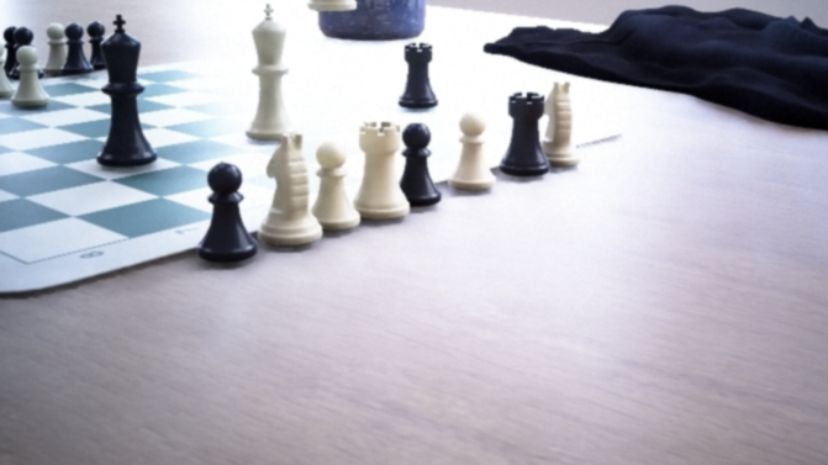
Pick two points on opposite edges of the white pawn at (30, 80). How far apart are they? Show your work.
Real size ≈ 3.3 cm
Endpoints: (30, 45), (30, 106)
Size in pixels = 106 − 45 = 61 px
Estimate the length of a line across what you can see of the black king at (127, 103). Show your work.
Real size ≈ 5.8 cm
Endpoints: (127, 33), (127, 167)
Size in pixels = 167 − 33 = 134 px
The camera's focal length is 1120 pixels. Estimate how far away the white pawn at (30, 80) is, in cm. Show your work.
Depth = focal length × real size ÷ size in pixels = 1120 × 3.3 ÷ 61 = 60.6 cm
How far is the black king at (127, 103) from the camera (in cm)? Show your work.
Depth = focal length × real size ÷ size in pixels = 1120 × 5.8 ÷ 134 = 48.5 cm
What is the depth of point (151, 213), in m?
0.426
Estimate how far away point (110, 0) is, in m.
1.227
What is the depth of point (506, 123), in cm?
60.2
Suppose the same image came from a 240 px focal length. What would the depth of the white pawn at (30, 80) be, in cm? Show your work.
Depth = focal length × real size ÷ size in pixels = 240 × 3.3 ÷ 61 = 13.0 cm
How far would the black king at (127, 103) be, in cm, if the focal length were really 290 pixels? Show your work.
Depth = focal length × real size ÷ size in pixels = 290 × 5.8 ÷ 134 = 12.6 cm
